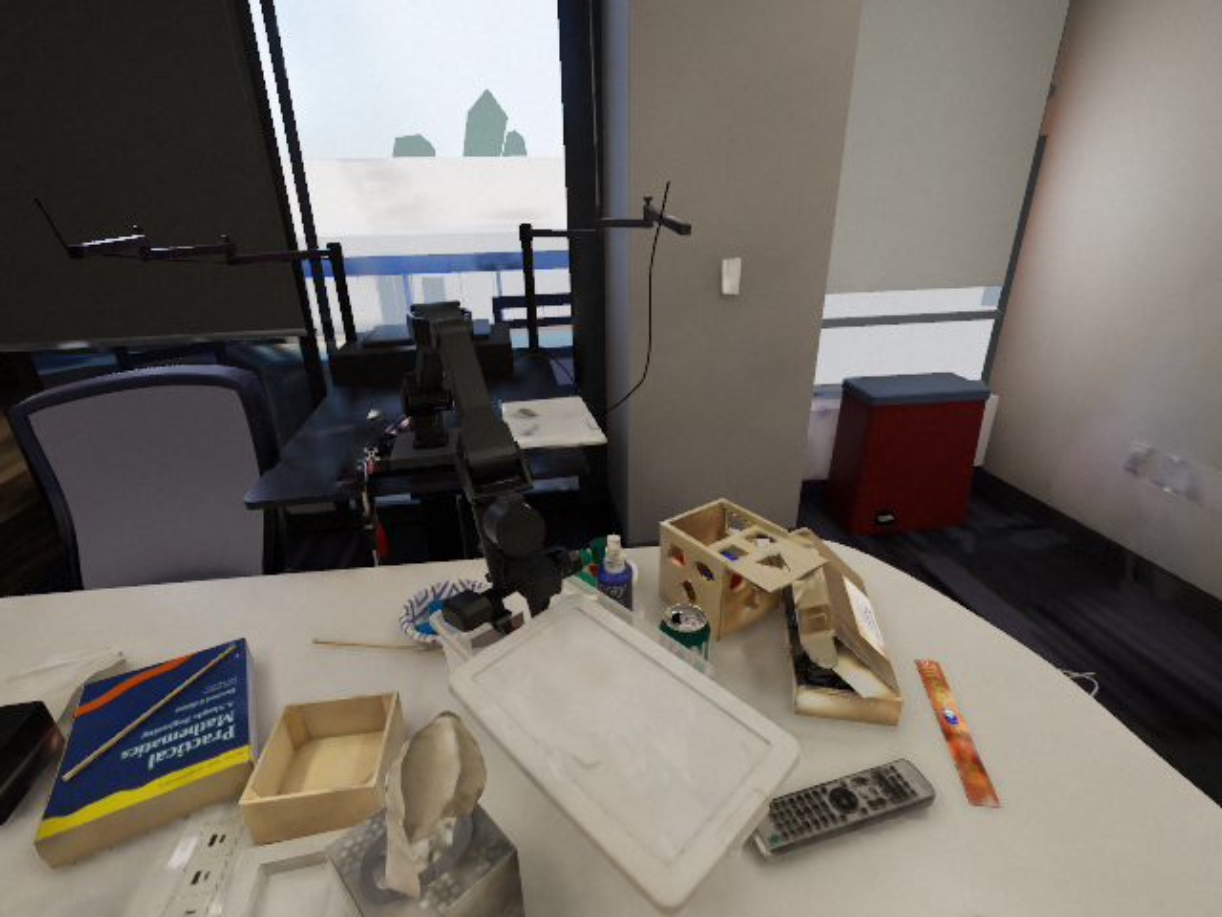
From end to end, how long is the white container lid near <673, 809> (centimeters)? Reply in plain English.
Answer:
32.9 centimetres.
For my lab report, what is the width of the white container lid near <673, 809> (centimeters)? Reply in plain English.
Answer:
The white container lid near <673, 809>: about 20.4 centimetres.
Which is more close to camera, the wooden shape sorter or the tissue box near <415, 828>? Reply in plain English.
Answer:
Pretty sure it's the tissue box.
